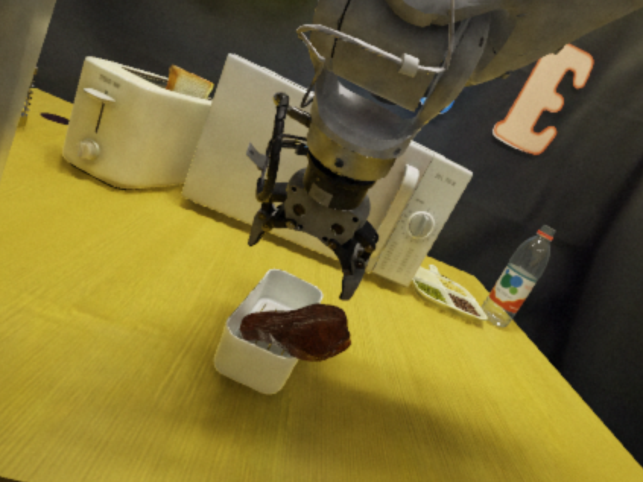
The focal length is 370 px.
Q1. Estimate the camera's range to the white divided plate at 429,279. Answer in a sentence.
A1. Its depth is about 825 mm.

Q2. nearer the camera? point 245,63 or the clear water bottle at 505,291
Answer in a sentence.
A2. The nearer one is point 245,63.

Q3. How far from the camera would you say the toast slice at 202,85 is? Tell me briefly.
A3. Roughly 672 mm from the viewpoint.

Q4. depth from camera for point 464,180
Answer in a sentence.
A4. It's roughly 609 mm from the lens.

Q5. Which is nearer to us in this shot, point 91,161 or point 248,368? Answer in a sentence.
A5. Point 248,368 sits closer.

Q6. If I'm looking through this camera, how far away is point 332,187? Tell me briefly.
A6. 299 mm, roughly.

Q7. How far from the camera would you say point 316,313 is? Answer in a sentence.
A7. The camera is 358 mm from point 316,313.

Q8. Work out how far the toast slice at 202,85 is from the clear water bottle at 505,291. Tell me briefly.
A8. Estimated: 695 mm.

